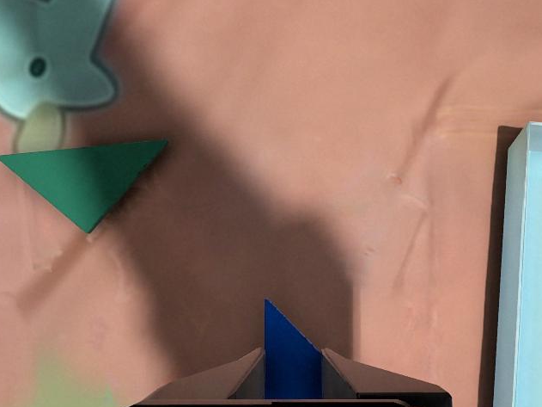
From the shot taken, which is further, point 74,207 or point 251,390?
point 74,207

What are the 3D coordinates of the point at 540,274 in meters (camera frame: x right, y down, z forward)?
(0.123, 0.032, 0.215)

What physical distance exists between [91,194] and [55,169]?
0.021 metres

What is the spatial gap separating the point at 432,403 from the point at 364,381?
18 millimetres

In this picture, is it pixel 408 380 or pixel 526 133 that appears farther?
pixel 526 133

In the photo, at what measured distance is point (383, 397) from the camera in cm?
10.1

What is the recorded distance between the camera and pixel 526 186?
0.198 meters

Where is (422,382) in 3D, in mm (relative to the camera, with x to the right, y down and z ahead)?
(36, 42, 112)

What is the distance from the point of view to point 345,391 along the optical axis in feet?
0.380

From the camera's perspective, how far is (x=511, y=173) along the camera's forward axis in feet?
0.718

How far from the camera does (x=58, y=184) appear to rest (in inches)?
9.24

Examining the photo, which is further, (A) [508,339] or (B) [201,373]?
(A) [508,339]

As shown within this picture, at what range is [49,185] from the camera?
0.771ft

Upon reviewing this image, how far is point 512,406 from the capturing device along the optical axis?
18.3 centimetres

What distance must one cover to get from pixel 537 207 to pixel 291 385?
14.1cm

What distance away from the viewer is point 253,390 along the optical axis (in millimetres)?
140

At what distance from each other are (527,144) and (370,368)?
0.128 metres

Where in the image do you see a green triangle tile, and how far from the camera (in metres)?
[94,193], 0.234 metres
